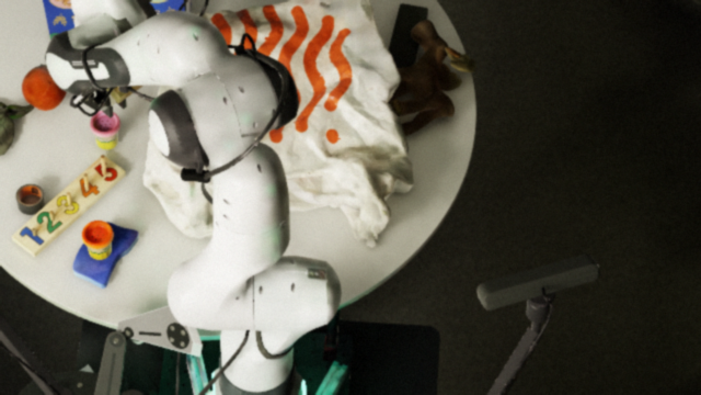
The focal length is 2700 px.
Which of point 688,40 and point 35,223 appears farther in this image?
point 688,40

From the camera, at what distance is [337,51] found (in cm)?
457.6

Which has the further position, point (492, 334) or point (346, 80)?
point (492, 334)

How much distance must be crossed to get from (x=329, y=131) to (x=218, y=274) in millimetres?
637

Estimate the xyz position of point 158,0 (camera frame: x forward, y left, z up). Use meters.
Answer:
(4.614, 0.328, 0.336)

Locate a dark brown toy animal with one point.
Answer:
(432, 83)

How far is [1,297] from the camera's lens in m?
5.650

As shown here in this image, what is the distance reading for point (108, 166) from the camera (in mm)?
4519

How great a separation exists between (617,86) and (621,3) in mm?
233

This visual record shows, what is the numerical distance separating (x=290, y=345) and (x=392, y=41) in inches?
30.65

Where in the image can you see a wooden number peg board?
(78, 204)

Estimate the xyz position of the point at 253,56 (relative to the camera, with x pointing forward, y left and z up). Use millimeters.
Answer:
(3842, 138, 200)

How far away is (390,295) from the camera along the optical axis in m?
5.657

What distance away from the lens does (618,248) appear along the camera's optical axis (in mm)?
5726

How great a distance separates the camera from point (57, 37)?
4.119 meters

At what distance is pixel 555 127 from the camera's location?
5904mm

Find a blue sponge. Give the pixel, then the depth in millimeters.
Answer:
(126,236), 4437 millimeters

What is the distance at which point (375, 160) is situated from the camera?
4480mm

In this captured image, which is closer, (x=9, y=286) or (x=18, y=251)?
(x=18, y=251)

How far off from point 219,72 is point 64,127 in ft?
2.692

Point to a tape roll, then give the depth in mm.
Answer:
[39, 205], 4468 mm
